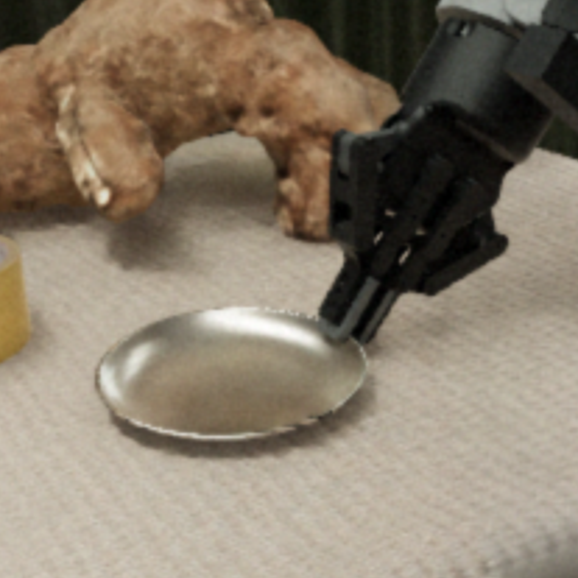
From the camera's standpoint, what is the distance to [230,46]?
2.711 ft

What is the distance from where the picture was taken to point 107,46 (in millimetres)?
835

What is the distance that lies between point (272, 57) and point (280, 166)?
71mm

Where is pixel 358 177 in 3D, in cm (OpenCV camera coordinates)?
(3.4, -5.6, 65.1)

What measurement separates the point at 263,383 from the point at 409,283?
95 millimetres

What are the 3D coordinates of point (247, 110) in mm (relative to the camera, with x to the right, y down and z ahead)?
(-27, -113, 820)

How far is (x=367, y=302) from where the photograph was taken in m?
0.682

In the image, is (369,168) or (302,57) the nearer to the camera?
(369,168)

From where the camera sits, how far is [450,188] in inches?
27.10

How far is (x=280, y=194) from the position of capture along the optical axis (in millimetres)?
852

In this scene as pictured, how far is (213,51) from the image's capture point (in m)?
0.826

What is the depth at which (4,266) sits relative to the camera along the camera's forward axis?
27.57 inches

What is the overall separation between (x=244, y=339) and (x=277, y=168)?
0.587ft

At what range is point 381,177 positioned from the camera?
2.226ft

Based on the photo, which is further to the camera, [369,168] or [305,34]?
[305,34]

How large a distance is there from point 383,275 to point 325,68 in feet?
0.643

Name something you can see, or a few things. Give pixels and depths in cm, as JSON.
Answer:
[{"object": "small steel plate", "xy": [247, 350], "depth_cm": 70.2}]
